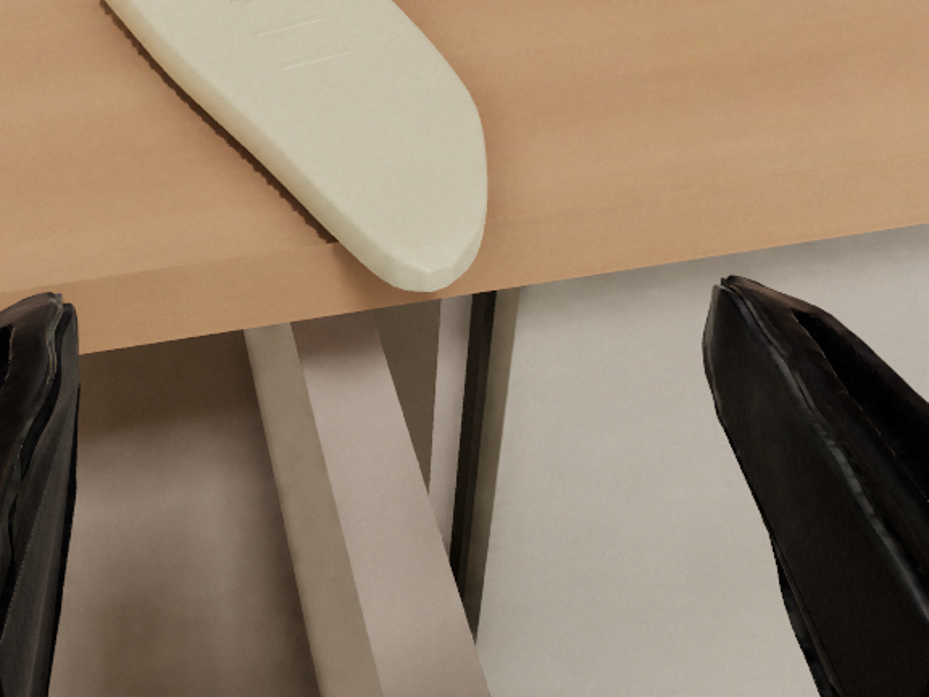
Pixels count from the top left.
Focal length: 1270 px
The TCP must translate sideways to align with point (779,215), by seven centimetres right.
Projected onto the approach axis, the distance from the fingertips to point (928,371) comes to twelve centimetres.
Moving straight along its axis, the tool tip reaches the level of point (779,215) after eight centimetres.
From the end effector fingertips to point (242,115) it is nine centimetres.
